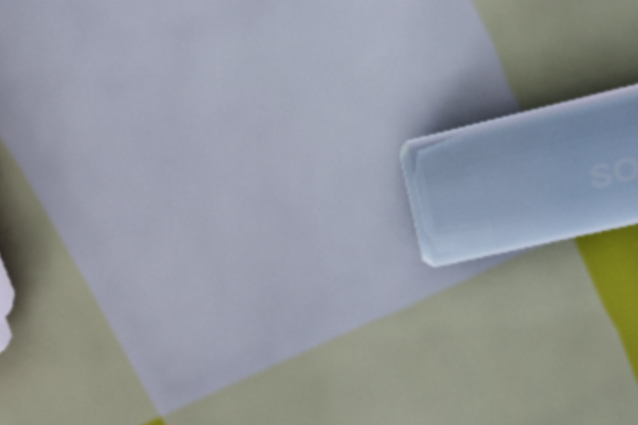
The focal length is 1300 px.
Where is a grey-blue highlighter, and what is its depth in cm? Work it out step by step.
Pixel: (469, 191)
Opposite edges: (561, 103), (589, 233)
Size in pixels = √((589 - 561)² + (233 - 103)²) = 133 px
Real size ≈ 1.5 cm
Distance = focal length × real size / size in pixels = 1300 × 1.5 / 133 = 14.7 cm
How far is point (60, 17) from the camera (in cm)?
15.2
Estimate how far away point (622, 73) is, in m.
0.145
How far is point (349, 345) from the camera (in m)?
0.160
